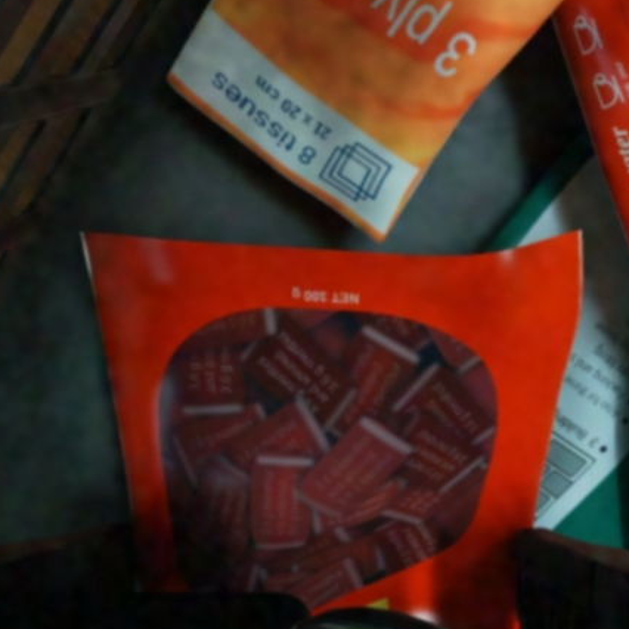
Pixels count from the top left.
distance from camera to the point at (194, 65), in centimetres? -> It's about 16.9 centimetres away.
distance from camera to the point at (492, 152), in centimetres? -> It's about 19.9 centimetres away.
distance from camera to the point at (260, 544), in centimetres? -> It's about 19.6 centimetres away.
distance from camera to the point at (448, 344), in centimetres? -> It's about 17.9 centimetres away.
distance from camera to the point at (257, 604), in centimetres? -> It's about 13.2 centimetres away.
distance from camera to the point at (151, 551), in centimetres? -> It's about 20.3 centimetres away.
